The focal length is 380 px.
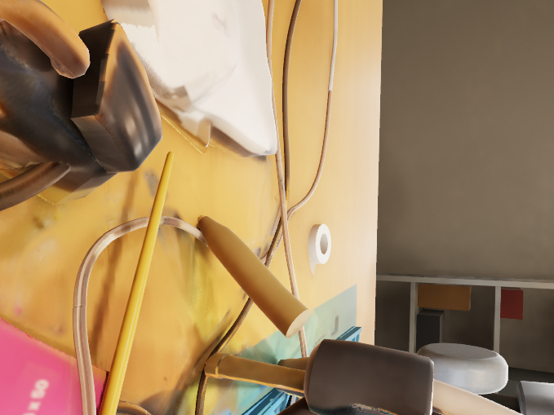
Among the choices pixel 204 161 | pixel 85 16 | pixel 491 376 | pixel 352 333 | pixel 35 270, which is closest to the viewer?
pixel 35 270

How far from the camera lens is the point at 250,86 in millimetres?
237

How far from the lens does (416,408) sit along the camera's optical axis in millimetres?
136

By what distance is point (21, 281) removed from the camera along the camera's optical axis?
0.437 ft

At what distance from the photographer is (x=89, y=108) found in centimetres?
10.8

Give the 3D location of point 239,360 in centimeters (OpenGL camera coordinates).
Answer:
(-2.0, -8.4, -19.5)

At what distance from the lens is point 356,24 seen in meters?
0.49

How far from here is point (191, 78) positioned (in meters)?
0.18

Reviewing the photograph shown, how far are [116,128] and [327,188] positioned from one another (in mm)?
295

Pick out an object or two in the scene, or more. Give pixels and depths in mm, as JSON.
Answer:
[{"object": "thin yellow rod", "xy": [143, 262], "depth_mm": 154}, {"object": "tripod", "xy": [343, 381], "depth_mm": 149}]

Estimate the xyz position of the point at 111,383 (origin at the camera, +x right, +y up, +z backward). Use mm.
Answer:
(-63, -68, -137)

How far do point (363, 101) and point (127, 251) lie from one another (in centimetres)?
41.3

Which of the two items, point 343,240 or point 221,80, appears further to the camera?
point 343,240

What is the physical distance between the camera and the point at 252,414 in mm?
245

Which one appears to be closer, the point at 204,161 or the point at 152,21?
the point at 152,21

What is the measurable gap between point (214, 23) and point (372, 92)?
0.41 m

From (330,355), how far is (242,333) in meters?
0.10

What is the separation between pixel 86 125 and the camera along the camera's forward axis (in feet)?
0.38
